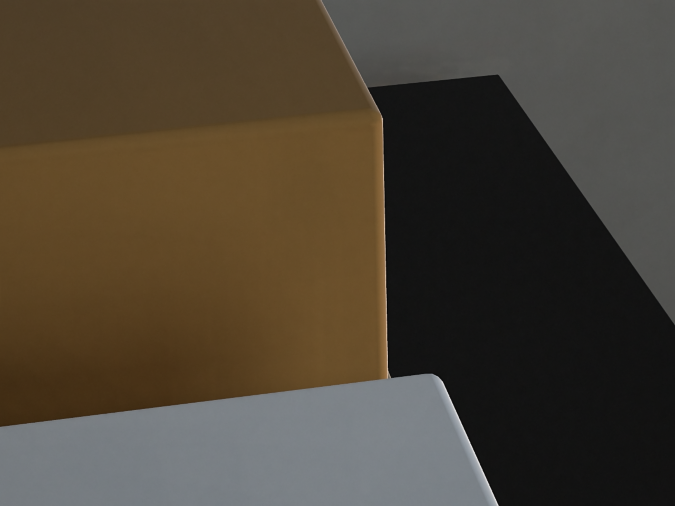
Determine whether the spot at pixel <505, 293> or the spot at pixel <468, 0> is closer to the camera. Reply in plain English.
The spot at pixel <505, 293>, it seems.
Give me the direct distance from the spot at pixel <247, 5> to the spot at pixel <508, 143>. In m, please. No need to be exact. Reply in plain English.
1.7 m
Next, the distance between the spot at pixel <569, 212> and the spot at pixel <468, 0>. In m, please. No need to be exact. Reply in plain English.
Straight line: 0.6 m.
